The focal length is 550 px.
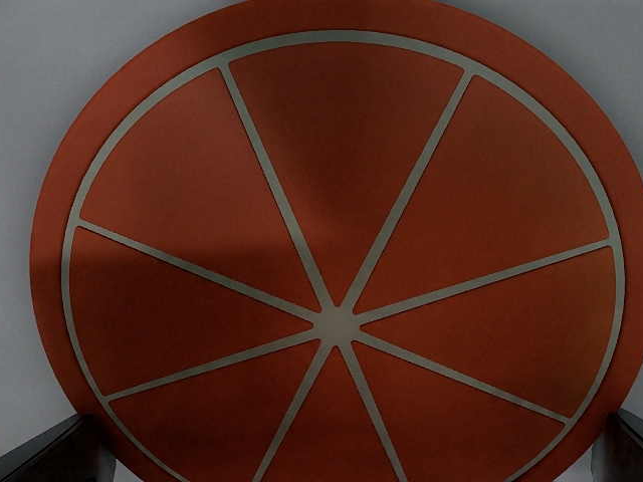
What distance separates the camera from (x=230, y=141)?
7.7cm

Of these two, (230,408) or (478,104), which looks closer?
(478,104)

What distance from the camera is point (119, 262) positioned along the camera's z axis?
0.086 meters

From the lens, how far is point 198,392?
0.309 feet

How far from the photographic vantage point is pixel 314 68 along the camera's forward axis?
7.3 centimetres

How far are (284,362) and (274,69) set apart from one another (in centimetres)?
4.6

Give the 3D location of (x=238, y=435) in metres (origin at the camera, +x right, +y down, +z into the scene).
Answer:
(-0.015, 0.034, 0.097)

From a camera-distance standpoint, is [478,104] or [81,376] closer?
[478,104]

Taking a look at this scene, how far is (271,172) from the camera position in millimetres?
79

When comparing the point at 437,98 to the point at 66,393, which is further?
the point at 66,393

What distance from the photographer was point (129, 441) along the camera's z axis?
9.9 cm

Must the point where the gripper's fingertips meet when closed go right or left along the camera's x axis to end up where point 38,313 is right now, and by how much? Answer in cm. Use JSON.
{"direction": "left", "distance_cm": 5.0}

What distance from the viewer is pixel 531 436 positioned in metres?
0.094

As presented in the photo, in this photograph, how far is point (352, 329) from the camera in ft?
0.290

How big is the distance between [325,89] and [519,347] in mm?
51

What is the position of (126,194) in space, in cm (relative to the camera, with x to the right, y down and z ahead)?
(-2.9, -0.7, 8.1)

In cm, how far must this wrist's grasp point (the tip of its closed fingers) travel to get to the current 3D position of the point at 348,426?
0.5

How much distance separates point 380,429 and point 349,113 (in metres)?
0.055

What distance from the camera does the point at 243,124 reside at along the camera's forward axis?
0.077m

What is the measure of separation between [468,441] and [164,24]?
0.089m

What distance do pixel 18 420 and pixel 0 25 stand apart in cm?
8.8

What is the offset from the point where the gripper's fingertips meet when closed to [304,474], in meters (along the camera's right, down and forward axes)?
(-0.007, 0.007, 0.001)

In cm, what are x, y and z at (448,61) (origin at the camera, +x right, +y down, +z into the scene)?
(1.7, -2.4, 7.2)
